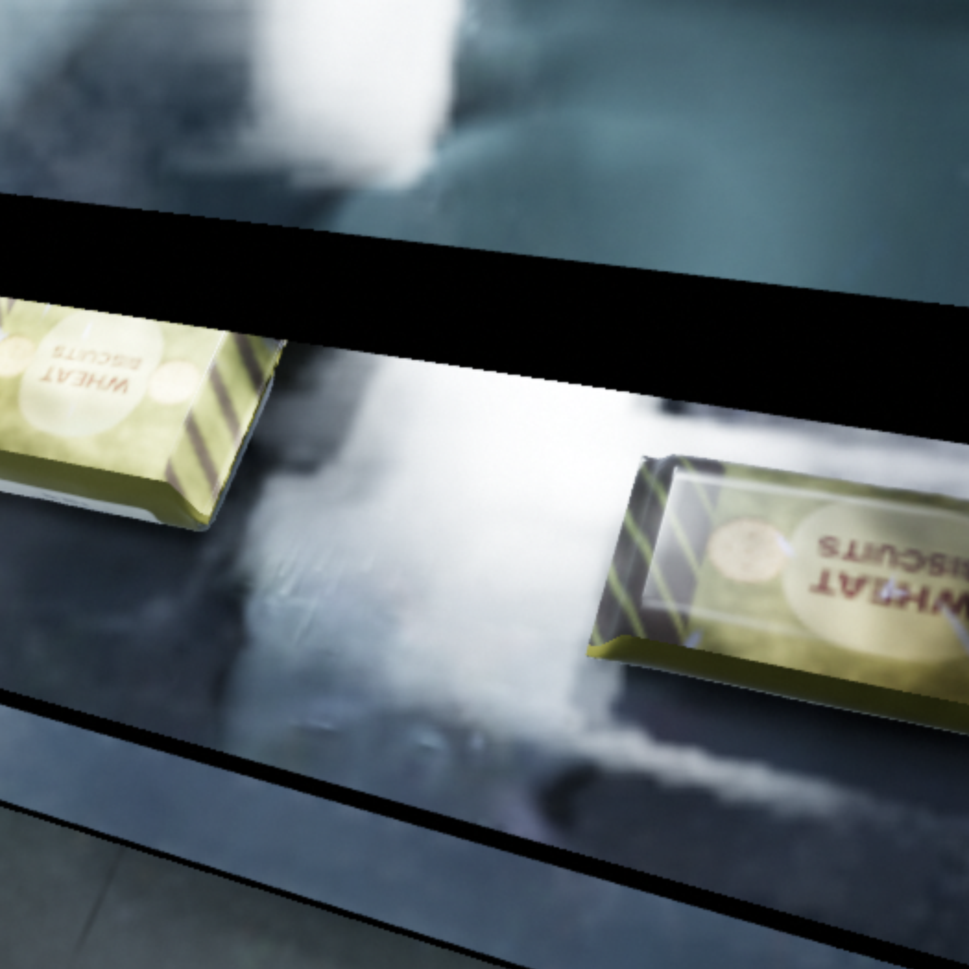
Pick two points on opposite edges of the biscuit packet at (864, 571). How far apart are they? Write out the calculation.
Real size ≈ 9.8 cm
Edge pixels: (836, 708), (883, 485)
Size in the image = sqrt((883 - 836)^2 + (708 - 485)^2) = 228 px
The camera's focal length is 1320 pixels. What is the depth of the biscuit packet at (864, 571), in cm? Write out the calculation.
Depth = focal length * real size / size in the image = 1320 * 9.8 / 228 = 56.7 cm
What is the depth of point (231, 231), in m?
0.237
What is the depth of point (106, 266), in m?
0.263
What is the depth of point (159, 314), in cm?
27.3
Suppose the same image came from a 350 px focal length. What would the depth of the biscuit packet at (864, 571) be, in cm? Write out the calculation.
Depth = focal length * real size / size in the image = 350 * 9.8 / 228 = 15.0 cm
